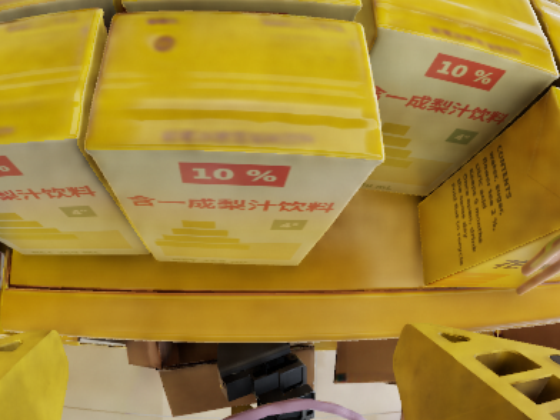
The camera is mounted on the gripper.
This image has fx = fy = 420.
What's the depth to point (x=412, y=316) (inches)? approximately 7.3 in
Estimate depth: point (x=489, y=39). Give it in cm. approximately 10.7 cm
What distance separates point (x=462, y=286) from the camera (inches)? approximately 7.5 in
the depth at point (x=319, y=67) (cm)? approximately 9.3 cm
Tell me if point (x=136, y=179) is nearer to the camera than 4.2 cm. no
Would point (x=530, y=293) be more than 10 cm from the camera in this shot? yes
